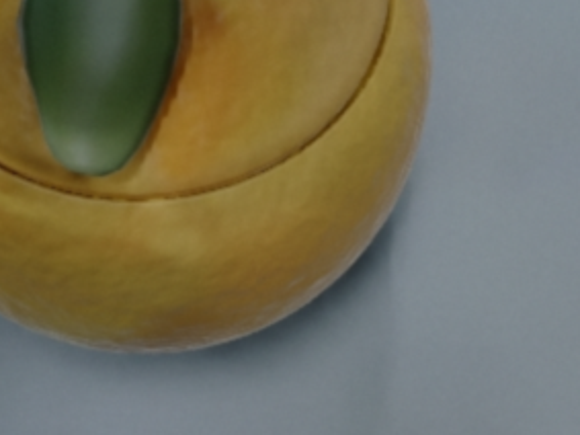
Q: For this image, is the camera closer to the spot at pixel (95, 142) or not, when compared with the spot at pixel (203, 335)?
A: yep
Q: depth of the orange jar at (269, 263)
Roughly is fine. Tell me briefly.
A: 4 inches from the camera.
Q: For this image, is the camera closer to the spot at pixel (5, 423) or not, when compared with the spot at pixel (64, 95)?
A: nope
Q: Which is closer: the spot at pixel (533, 280), the spot at pixel (150, 312)? Answer in a sentence.
A: The nearer one is the spot at pixel (150, 312).
Q: Quick check: how far is the orange jar at (269, 263) from the spot at pixel (533, 280)? Roughly is fine. Answer in a sentence.
A: It comes to 3 inches.
